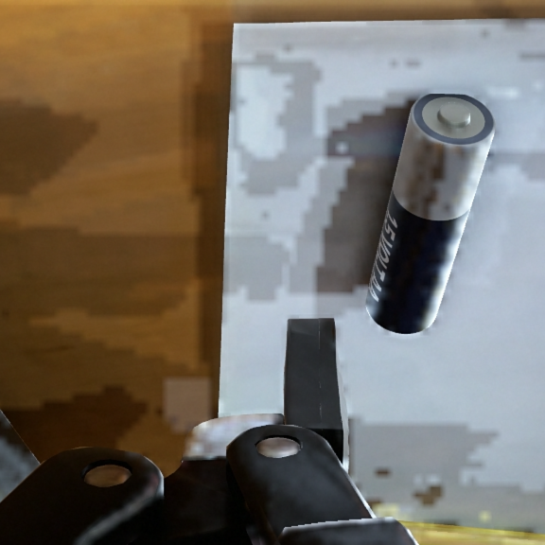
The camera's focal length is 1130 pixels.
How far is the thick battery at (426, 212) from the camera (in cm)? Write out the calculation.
True span ≈ 1.4 cm
Endpoints: (388, 200), (465, 224)
Apparent span = sqrt((465 - 388)^2 + (224 - 200)^2) = 81 px
Depth = focal length * true span / apparent span = 1130 * 1.4 / 81 = 19.5 cm
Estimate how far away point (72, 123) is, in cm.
19.9
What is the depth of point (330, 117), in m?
0.192
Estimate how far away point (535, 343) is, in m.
0.241
